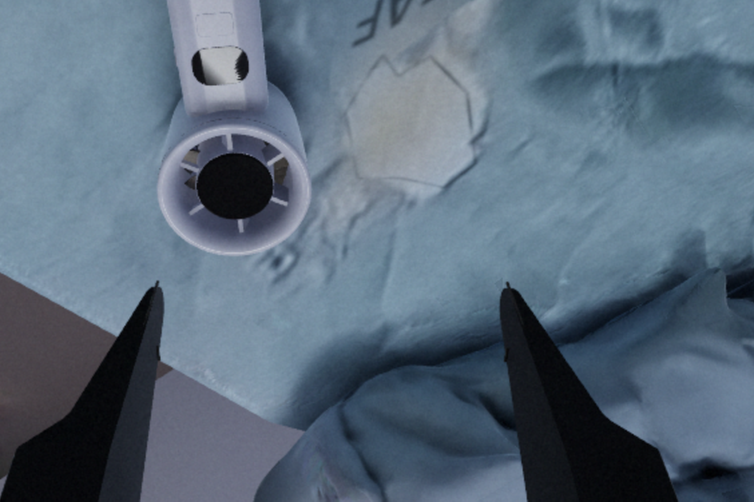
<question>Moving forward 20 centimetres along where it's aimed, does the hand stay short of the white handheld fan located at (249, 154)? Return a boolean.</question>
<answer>false</answer>
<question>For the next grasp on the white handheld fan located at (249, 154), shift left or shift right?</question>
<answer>left</answer>
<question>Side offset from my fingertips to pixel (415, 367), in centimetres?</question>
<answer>right: 6.4 centimetres</answer>
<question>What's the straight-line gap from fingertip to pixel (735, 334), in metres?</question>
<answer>0.335 metres</answer>
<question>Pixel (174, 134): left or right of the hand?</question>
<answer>left</answer>
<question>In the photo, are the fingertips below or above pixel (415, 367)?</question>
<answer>above</answer>
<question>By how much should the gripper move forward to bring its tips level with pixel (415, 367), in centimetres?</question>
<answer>14.9 centimetres</answer>
